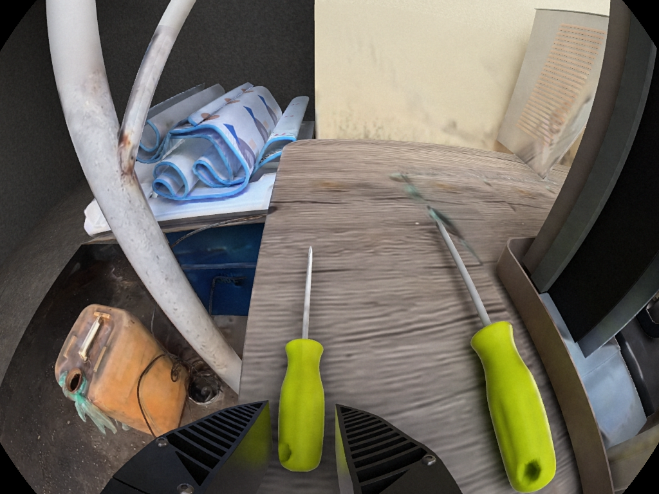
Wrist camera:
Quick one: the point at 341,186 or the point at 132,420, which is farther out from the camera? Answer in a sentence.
Between the point at 132,420 and the point at 341,186, the more distant from the lens is the point at 132,420.
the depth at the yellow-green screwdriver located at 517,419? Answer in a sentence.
The camera depth at the yellow-green screwdriver located at 517,419 is 7.5 centimeters.
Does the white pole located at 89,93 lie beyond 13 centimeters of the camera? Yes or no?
Yes
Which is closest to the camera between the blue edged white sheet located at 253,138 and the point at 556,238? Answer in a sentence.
Of the blue edged white sheet located at 253,138 and the point at 556,238, the lower depth value goes to the point at 556,238.
